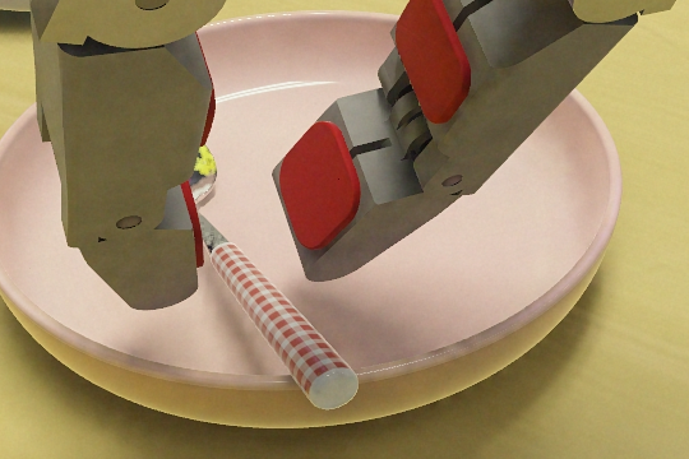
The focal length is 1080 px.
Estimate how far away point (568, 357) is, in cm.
32.8
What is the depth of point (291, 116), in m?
0.430
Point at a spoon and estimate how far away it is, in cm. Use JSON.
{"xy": [292, 334], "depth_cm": 27.5}
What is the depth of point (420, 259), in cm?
35.8
